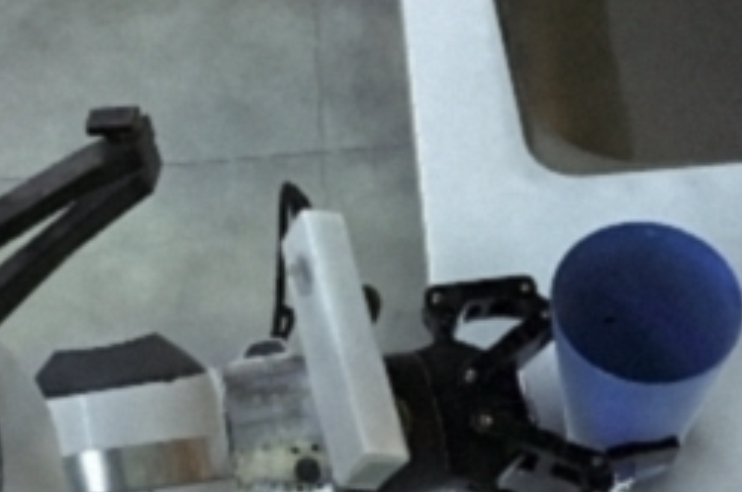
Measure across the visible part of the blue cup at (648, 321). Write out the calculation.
Physical size: about 10.6 cm
Opposite edges: (637, 222), (662, 438)
Size in the image = sqrt((662 - 637)^2 + (438 - 222)^2) = 217 px
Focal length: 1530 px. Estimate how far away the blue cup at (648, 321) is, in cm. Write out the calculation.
Distance = focal length * physical size / size in the image = 1530 * 10.6 / 217 = 74.7 cm
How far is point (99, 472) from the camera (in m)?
0.642
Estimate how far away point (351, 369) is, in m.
0.689
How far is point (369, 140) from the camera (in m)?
1.995
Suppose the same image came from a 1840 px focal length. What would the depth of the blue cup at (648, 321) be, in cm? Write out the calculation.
Distance = focal length * physical size / size in the image = 1840 * 10.6 / 217 = 89.9 cm
